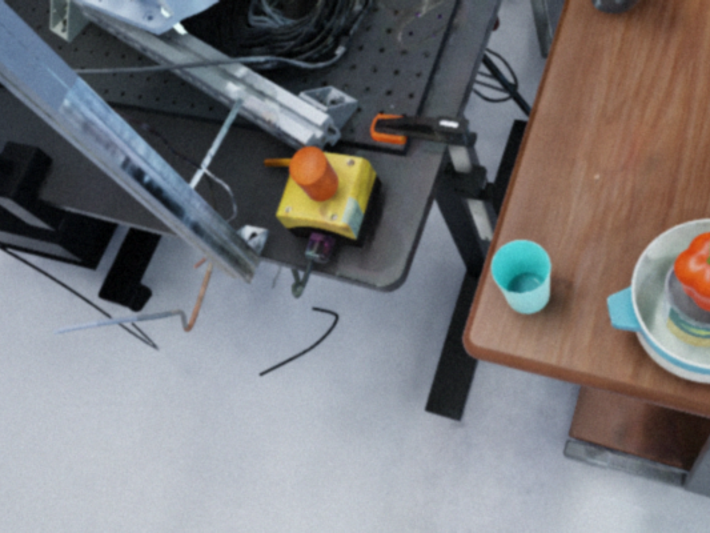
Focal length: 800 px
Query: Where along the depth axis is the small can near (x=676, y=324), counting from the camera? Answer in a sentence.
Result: The small can near (x=676, y=324) lies at roughly 64.3 centimetres from the camera.
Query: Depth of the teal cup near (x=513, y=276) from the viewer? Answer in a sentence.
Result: The z-distance from the camera to the teal cup near (x=513, y=276) is 72.6 centimetres.
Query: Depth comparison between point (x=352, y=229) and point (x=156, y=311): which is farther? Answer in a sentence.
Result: Of the two, point (x=352, y=229) and point (x=156, y=311), the farther is point (x=156, y=311).
